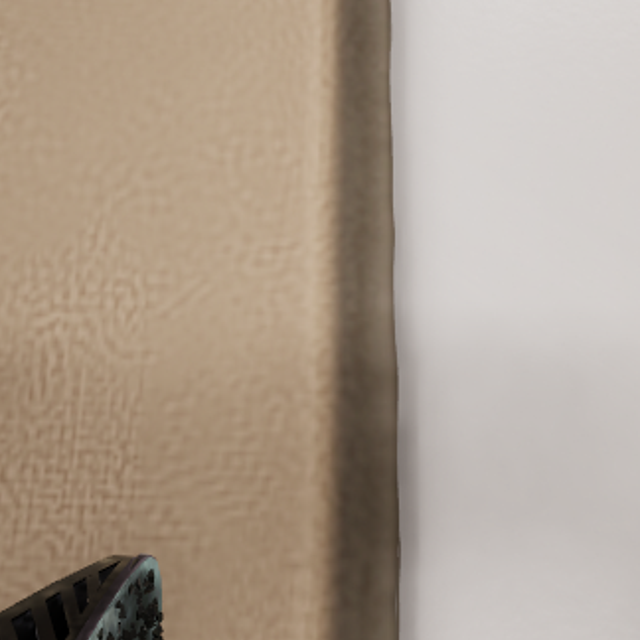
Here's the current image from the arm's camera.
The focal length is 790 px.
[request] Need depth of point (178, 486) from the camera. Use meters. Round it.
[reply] About 0.13m.
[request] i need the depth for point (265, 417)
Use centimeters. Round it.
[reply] About 13cm.
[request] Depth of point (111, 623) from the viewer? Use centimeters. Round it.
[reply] About 8cm.
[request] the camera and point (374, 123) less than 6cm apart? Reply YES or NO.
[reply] NO.
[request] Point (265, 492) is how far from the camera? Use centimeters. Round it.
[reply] About 13cm.
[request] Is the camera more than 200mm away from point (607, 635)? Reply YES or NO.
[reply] NO.
